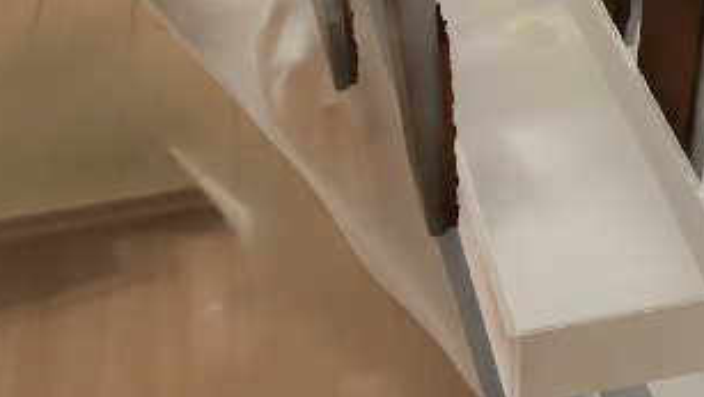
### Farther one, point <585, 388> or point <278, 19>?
point <278, 19>

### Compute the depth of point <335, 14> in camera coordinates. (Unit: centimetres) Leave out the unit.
27.0

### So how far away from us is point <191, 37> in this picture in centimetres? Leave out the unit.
115.8

